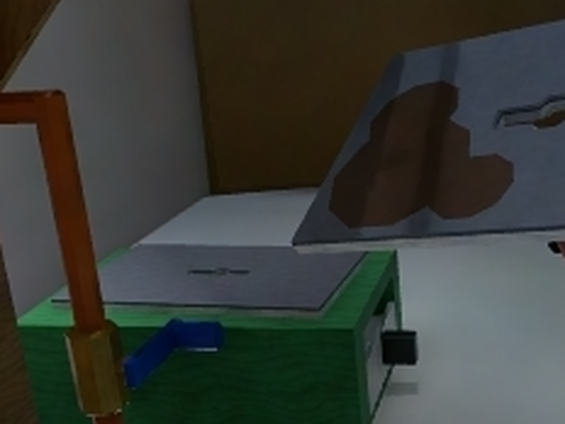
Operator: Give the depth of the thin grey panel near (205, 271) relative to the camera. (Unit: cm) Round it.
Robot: 59 centimetres.
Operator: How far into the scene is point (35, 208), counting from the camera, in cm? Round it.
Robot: 80 centimetres.
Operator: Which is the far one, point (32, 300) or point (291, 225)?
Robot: Point (291, 225).
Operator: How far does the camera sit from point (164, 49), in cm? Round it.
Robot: 105 centimetres.
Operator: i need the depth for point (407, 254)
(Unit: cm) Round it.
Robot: 83 centimetres.
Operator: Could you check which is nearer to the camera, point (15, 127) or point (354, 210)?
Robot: Point (354, 210).
